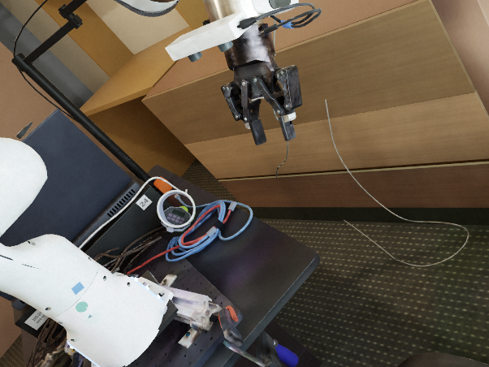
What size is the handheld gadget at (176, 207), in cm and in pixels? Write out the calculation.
Physical size ≈ 10.1 cm
Edges: (176, 190), (176, 231)
Size in pixels = 231 - 190 = 41 px
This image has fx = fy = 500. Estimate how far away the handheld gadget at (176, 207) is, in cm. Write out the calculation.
Depth = focal length · physical size / size in pixels = 500 · 10.1 / 41 = 123.2 cm
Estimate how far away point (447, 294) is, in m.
1.51
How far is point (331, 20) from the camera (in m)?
1.35
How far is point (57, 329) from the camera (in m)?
1.19
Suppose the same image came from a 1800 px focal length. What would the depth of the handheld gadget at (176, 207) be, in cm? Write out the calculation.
Depth = focal length · physical size / size in pixels = 1800 · 10.1 / 41 = 443.4 cm
